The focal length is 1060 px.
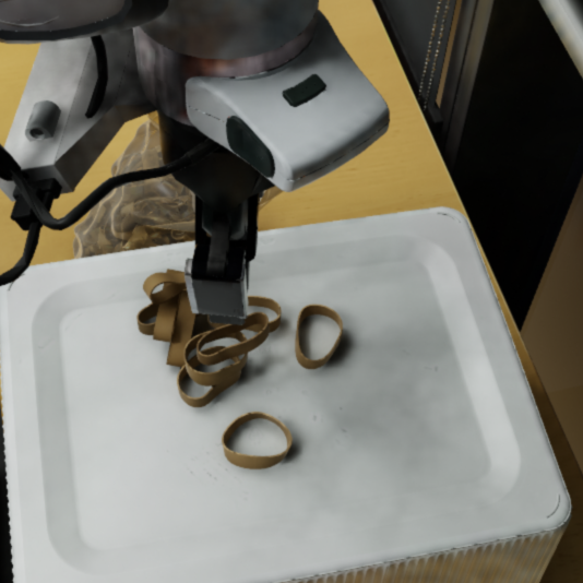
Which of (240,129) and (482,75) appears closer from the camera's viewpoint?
(240,129)

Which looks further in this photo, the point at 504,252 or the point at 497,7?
the point at 504,252

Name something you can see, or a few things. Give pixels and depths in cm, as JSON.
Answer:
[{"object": "rubber band", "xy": [312, 308], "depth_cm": 76.7}, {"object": "brown rubber bands", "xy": [204, 381], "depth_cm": 72.1}]

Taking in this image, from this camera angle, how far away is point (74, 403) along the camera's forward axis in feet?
2.389

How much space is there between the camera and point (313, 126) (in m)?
0.477

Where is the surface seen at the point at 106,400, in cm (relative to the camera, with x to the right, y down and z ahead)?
(-12.7, 7.5, 73.0)

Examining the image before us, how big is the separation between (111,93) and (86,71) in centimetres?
1.8

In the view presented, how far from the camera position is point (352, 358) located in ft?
2.473

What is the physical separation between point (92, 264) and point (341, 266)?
185 mm

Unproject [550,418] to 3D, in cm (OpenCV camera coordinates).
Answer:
(22.0, 10.8, 90.6)

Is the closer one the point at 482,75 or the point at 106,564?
the point at 106,564

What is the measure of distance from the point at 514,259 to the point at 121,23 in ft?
3.337

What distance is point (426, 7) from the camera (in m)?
1.154

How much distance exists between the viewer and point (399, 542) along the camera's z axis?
67.2cm

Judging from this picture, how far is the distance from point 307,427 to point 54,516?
0.177m

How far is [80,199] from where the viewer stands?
3.354ft

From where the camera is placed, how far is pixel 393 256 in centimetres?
80.3

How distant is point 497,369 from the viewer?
0.744 m
